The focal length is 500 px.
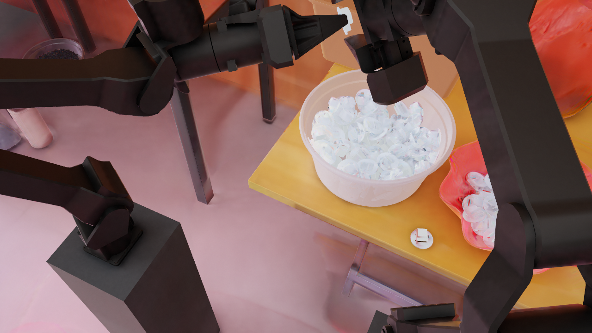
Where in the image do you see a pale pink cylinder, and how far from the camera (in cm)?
(33,134), 144.1 cm

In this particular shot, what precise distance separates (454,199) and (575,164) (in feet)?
1.591

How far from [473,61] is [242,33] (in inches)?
12.29

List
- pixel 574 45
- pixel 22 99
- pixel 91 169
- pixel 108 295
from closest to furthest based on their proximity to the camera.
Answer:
pixel 22 99, pixel 91 169, pixel 108 295, pixel 574 45

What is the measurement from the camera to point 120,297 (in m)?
0.702

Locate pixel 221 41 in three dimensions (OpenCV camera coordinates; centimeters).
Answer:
(-8.3, -14.0, 56.6)

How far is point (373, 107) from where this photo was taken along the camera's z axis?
82.4cm

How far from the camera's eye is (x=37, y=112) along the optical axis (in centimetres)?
141.9

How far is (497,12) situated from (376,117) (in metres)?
0.494

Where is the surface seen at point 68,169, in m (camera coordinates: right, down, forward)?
(-0.282, 0.004, 0.625)

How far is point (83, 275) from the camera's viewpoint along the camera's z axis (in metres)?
0.722

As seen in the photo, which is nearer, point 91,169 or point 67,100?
point 67,100

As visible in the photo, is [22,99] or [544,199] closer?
[544,199]

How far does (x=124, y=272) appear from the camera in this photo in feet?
2.378

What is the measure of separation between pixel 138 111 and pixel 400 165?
40.8 centimetres

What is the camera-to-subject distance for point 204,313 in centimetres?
102.1

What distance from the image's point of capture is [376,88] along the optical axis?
1.739 ft

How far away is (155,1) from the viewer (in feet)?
1.631
